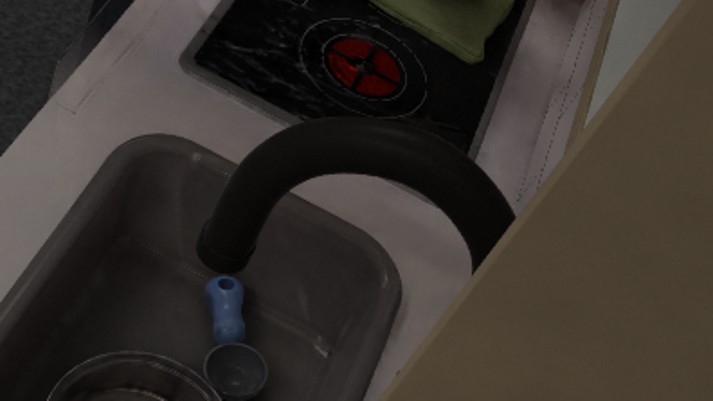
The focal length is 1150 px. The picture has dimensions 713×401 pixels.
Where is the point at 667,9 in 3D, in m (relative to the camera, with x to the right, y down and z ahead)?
(0.082, -0.050, 0.303)

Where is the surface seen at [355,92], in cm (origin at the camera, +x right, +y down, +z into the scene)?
(-0.1, -7.0, 75.0)

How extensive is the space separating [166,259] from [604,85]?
16.34 inches

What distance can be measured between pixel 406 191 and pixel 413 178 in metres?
0.258

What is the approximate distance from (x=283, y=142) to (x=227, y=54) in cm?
26.7

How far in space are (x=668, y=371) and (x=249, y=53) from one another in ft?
1.616

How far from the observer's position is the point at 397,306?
0.648 meters

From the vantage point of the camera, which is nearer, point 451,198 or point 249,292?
point 451,198

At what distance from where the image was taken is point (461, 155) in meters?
0.461

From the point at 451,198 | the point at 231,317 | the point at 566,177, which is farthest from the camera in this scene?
the point at 231,317

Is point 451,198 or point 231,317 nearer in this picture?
point 451,198

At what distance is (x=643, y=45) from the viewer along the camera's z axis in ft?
1.009

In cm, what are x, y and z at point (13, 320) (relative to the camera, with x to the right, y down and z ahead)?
(-16.5, 5.8, 55.5)

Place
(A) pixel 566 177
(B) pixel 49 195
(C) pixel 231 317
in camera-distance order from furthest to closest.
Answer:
1. (C) pixel 231 317
2. (B) pixel 49 195
3. (A) pixel 566 177

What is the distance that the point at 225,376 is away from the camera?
0.658 meters

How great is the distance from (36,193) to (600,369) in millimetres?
398

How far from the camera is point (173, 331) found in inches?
26.23

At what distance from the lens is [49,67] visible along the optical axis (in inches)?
60.95

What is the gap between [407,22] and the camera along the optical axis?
31.99 inches

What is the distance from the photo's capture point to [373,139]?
0.458 meters

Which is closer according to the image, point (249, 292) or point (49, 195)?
point (49, 195)

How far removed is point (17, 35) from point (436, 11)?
905mm

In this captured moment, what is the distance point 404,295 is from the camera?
0.662 metres
